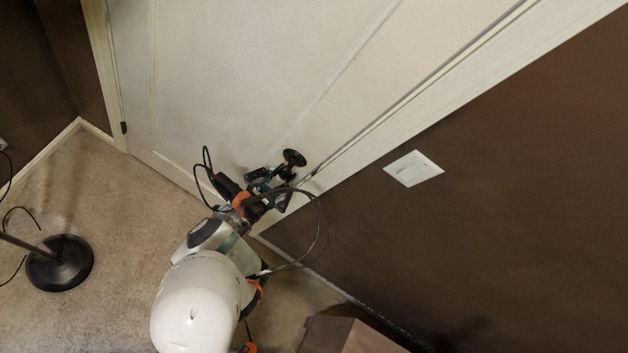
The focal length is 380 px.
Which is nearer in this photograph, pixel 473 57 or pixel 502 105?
pixel 473 57

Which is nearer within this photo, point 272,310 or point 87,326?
point 87,326

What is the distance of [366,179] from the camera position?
90.1cm

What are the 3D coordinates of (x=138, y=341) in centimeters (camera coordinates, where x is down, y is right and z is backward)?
(64.8, -69.0, -148.7)

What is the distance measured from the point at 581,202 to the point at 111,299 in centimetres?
157.9

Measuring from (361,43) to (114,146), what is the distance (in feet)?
4.685

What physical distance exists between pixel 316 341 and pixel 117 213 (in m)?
0.985

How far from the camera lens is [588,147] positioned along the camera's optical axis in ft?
1.780

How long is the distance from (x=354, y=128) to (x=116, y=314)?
1.289 metres

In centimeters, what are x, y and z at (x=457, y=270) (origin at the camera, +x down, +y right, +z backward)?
(26.5, 40.3, -106.1)

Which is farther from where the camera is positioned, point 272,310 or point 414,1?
point 272,310

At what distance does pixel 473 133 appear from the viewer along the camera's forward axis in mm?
625

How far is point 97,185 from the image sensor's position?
1.593 m

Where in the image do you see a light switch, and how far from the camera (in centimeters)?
(404, 176), 79.7 centimeters

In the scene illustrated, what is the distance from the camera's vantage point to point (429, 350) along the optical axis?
189.9 centimetres

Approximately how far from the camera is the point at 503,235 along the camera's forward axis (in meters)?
0.818

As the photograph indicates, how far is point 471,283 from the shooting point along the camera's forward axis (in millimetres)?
1081

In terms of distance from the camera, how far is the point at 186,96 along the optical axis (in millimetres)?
1020

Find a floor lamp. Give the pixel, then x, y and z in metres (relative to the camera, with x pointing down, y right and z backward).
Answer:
[54, 274], at (0.368, -0.969, -1.412)
